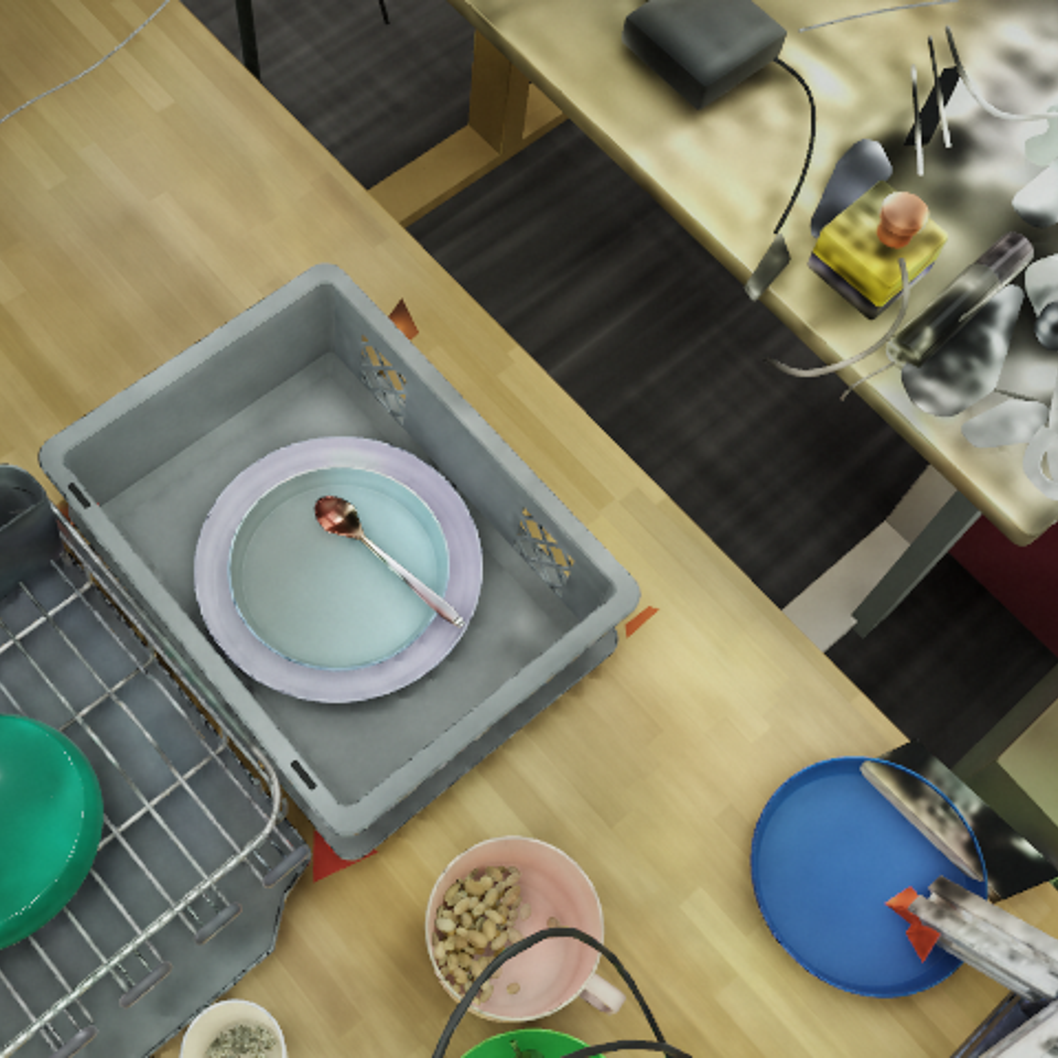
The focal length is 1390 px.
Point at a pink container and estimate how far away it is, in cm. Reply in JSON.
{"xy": [543, 882], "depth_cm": 107.3}
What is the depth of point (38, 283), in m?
1.291
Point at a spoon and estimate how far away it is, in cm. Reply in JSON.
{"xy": [342, 521], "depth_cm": 119.2}
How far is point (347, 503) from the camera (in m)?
1.197
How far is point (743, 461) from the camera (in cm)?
205.7
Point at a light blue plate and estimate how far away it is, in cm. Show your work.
Position in the image: (314, 605)
Opposite edges: (242, 519), (435, 616)
Size in pixels = sqrt((435 - 242)^2 + (616 - 519)^2) = 216 px
Actual size: about 18.4 cm
Distance from the camera = focal length * actual size / size in pixels = 1390 * 18.4 / 216 = 118.4 cm
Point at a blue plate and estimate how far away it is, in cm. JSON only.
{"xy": [814, 860], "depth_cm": 109.8}
